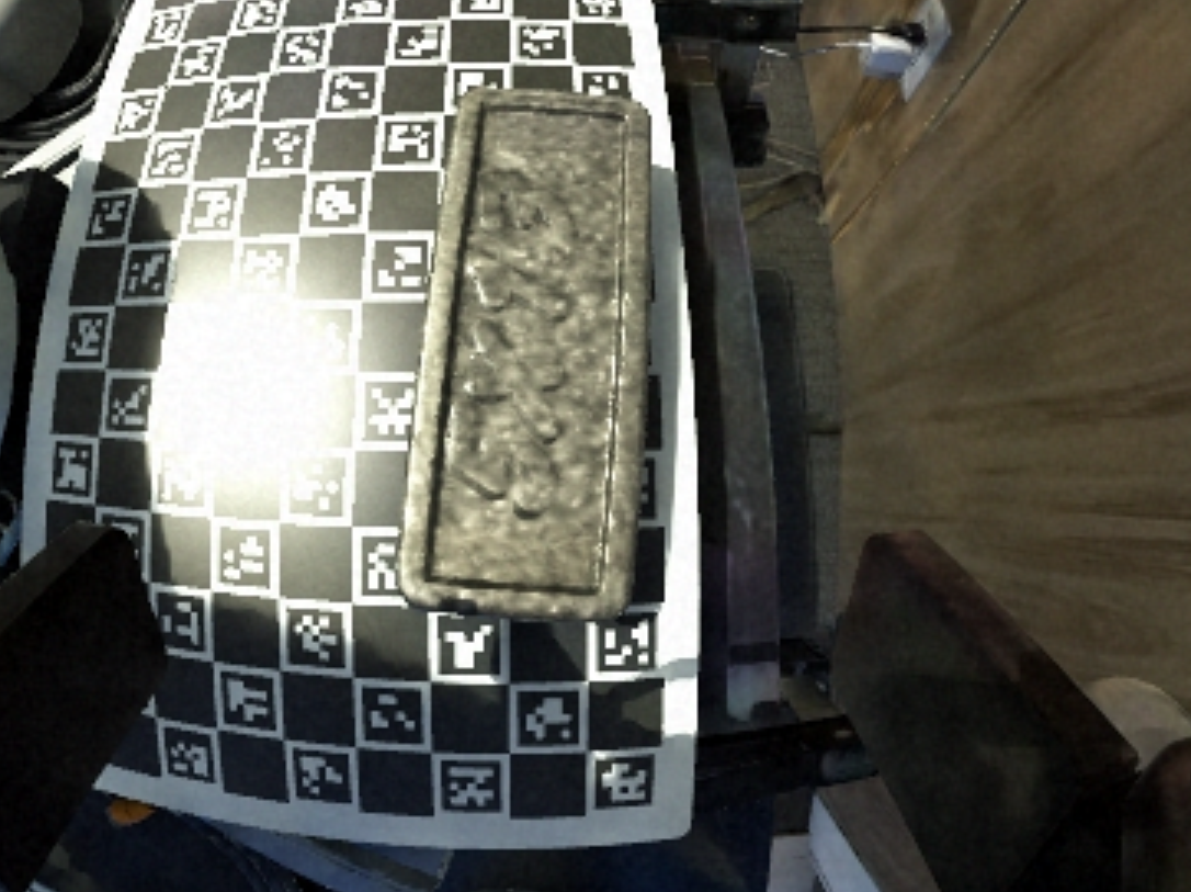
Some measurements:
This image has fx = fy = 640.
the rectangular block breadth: 50 mm.
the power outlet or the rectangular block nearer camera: The rectangular block.
